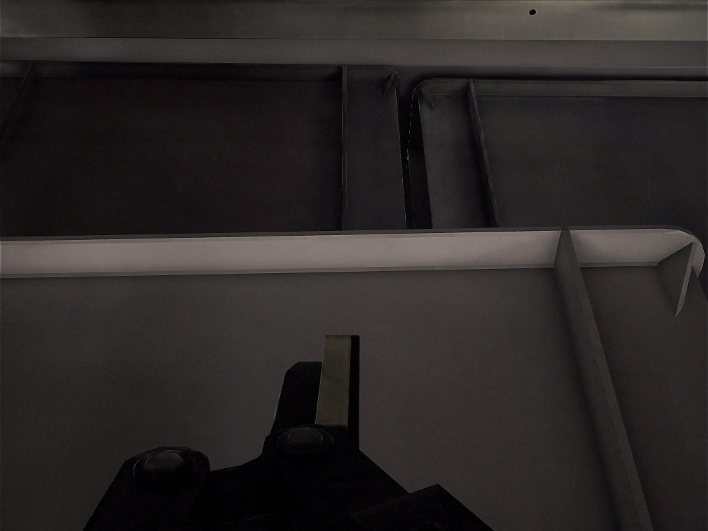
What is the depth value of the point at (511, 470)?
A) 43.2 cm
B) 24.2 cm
B) 24.2 cm

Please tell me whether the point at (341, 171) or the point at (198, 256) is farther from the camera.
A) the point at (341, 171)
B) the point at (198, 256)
A) the point at (341, 171)

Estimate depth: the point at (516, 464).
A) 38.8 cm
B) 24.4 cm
B) 24.4 cm

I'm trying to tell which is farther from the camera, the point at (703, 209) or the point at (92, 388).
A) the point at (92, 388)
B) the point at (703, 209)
B) the point at (703, 209)

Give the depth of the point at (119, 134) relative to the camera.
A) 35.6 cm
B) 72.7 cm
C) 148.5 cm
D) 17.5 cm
B) 72.7 cm

